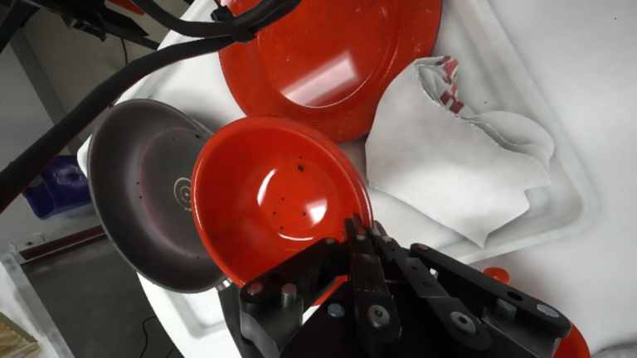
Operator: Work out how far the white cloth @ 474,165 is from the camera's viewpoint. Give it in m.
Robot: It's roughly 0.195 m from the lens.
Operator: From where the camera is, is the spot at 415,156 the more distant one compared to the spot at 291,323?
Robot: yes
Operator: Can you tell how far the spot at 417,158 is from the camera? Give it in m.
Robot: It's about 0.224 m away.
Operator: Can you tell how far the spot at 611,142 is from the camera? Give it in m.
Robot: Its depth is about 0.197 m.
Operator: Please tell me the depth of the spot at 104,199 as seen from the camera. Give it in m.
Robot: I'd estimate 0.364 m.
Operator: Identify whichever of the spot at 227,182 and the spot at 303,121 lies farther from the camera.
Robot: The spot at 303,121 sits farther back.
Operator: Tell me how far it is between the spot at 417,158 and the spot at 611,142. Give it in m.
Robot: They're about 0.179 m apart.
